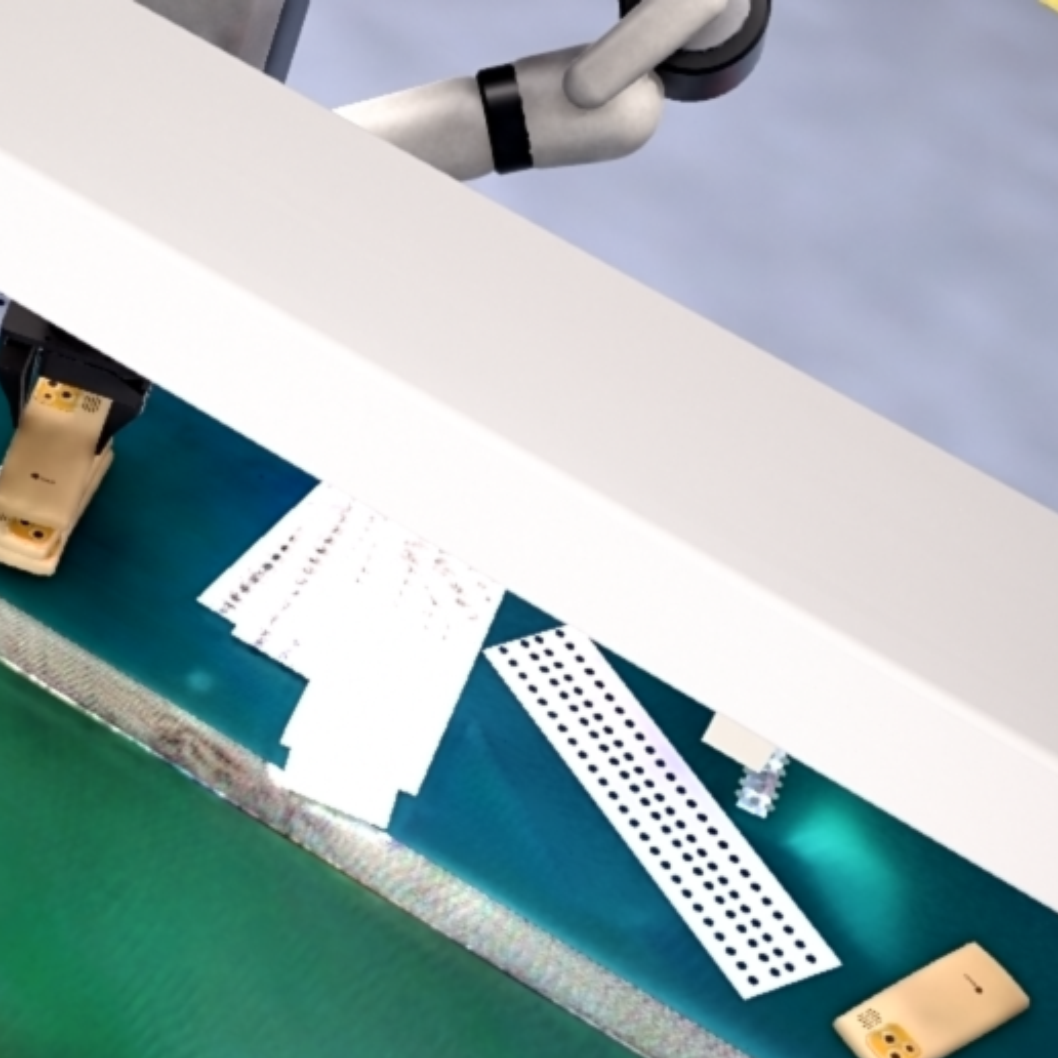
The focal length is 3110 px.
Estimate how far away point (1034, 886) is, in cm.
70.0
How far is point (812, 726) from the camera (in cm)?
70.8
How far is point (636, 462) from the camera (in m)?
0.71
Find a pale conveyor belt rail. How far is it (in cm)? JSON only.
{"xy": [341, 839], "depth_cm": 193.8}
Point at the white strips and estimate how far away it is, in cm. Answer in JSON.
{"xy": [374, 728], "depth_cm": 200.1}
